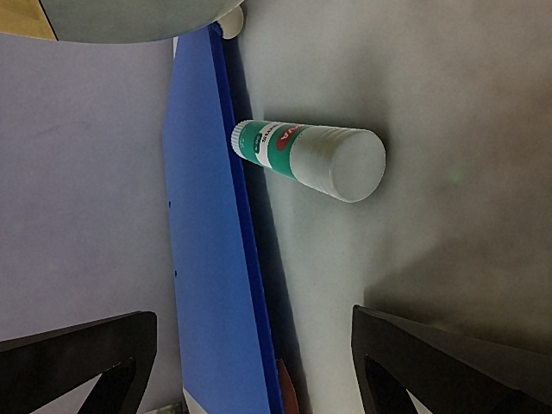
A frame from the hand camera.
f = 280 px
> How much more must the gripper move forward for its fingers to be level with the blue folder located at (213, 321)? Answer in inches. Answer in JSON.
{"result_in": 3.6}
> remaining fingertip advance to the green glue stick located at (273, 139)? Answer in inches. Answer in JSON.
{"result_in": 0.9}
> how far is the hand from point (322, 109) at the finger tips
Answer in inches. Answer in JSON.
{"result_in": 3.2}
